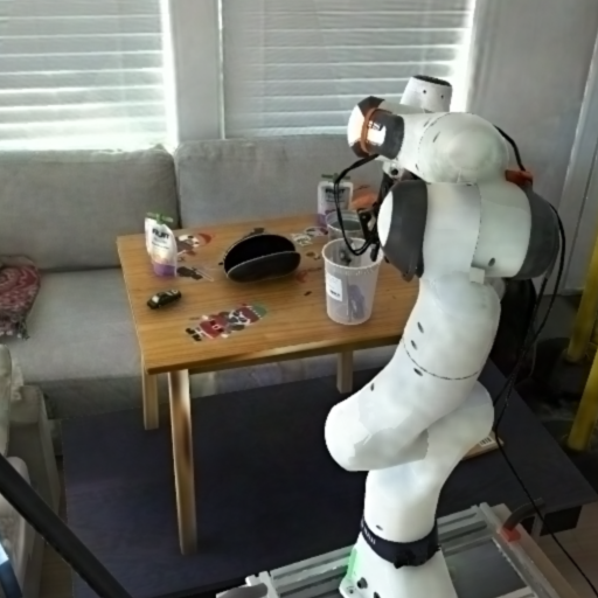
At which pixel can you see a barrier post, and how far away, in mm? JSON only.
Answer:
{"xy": [564, 367], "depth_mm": 2943}

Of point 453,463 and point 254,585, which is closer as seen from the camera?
point 453,463

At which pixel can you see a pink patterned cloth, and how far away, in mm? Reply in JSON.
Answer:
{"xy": [21, 292], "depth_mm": 2557}

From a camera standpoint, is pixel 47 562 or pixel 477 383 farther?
pixel 47 562

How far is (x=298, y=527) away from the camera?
1.86m

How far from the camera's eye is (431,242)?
3.129 feet

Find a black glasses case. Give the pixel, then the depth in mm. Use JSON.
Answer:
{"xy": [273, 263], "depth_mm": 1687}

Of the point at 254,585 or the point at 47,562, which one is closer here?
the point at 254,585

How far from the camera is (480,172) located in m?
1.00

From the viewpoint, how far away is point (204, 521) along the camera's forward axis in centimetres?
186.9

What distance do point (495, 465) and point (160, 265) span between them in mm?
967

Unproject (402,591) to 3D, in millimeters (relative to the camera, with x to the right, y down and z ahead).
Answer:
(157, 444, 1244)

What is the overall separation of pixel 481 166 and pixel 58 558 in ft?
5.82

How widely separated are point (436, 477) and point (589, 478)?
1.51 meters

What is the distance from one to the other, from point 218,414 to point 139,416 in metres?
0.21

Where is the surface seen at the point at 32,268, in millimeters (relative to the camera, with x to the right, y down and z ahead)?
(-858, -100, 2666)

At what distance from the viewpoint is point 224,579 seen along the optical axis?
1.74 m

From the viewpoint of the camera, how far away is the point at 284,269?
1.71 metres

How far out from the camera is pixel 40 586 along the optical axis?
7.178 feet

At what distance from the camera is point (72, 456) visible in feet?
6.68
